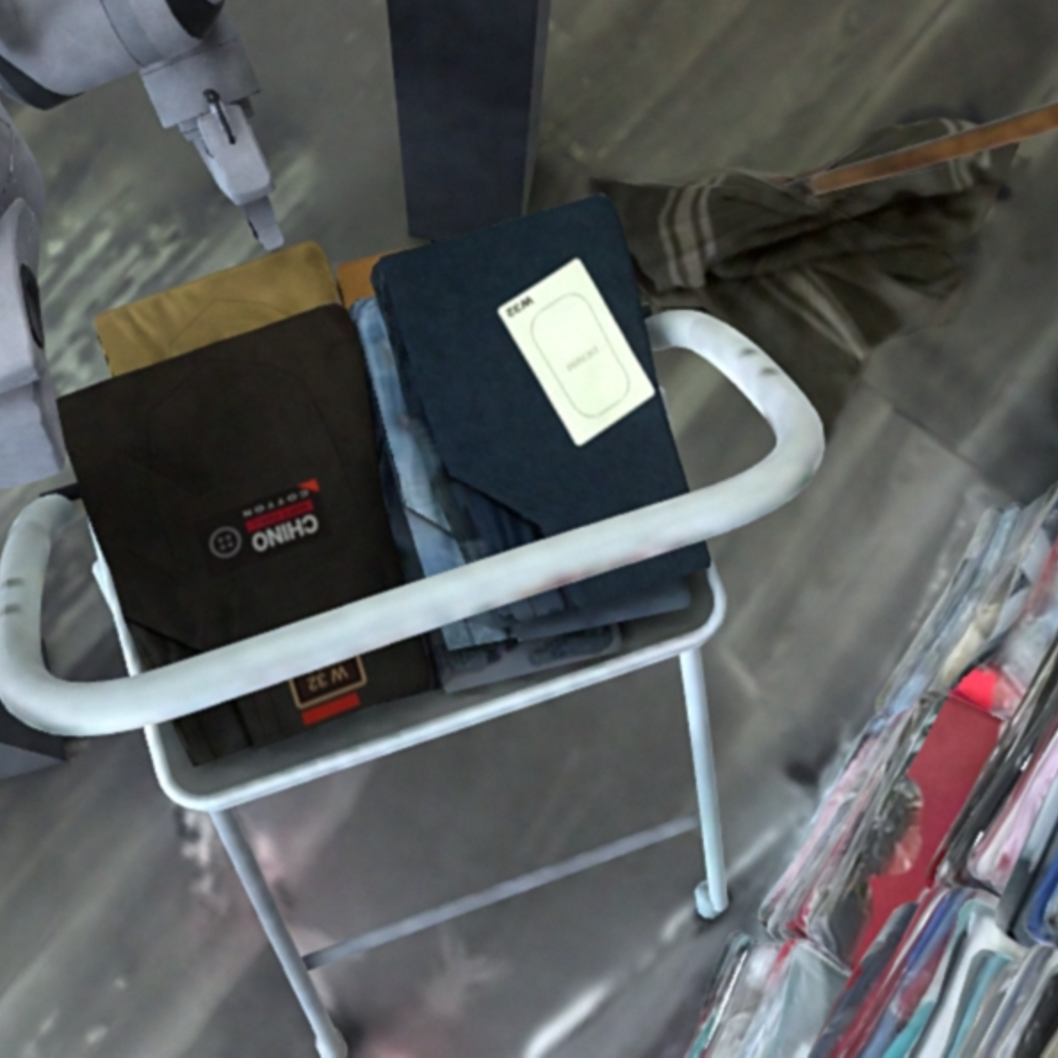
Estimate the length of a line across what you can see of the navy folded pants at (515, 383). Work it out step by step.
Real size ~ 16.9 cm
Opposite edges: (408, 415), (649, 345)
Apparent size = sqrt((649 - 408)**2 + (415 - 345)**2) = 251 px
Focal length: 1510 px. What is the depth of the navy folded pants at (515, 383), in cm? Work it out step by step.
Depth = focal length * real size / apparent size = 1510 * 16.9 / 251 = 101.7 cm
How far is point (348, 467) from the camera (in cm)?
99.8
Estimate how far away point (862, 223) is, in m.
1.874
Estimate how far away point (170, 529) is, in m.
0.992
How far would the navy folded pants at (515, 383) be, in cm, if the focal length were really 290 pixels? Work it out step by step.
Depth = focal length * real size / apparent size = 290 * 16.9 / 251 = 19.5 cm
